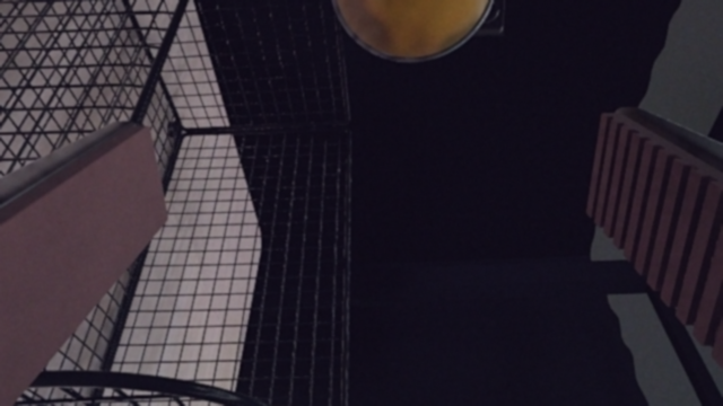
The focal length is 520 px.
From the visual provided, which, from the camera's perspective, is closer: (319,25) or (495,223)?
(319,25)

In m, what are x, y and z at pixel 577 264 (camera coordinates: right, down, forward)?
(0.706, 0.201, 1.699)

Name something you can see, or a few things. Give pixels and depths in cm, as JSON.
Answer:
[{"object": "black wire basket", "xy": [156, 67], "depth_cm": 20.5}]

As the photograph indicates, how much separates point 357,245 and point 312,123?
160.8 centimetres

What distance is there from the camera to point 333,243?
6.764 feet

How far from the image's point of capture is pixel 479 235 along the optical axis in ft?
6.656

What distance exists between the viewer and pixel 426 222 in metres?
2.005

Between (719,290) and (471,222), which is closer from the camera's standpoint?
(719,290)

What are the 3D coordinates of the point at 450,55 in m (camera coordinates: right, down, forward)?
(0.255, -0.424, 1.496)

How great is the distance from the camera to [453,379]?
175.0 centimetres

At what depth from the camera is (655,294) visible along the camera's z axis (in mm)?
1618

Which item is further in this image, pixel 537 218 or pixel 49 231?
pixel 537 218

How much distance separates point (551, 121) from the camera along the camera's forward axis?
167.7 cm

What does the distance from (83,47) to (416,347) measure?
1.740 meters

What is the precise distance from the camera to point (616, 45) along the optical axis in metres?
1.471

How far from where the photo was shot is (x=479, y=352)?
1.791 meters
